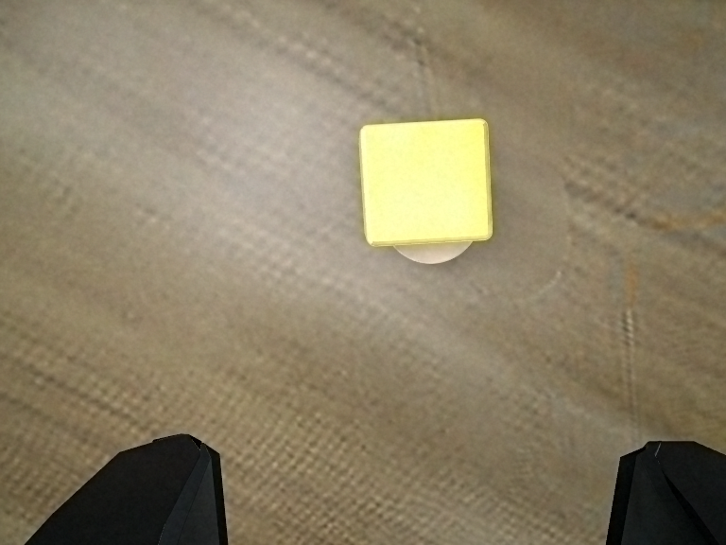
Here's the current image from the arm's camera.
1. How far does the yellow block at pixel [440, 164] lie from the point of view of this shot, in millimetres?
157 mm
2. How big is the gap between the gripper tips and point [109, 6], in millimetres?
187 mm
3. I'm aiming for the yellow block at pixel [440, 164]: left or right from here?
Right
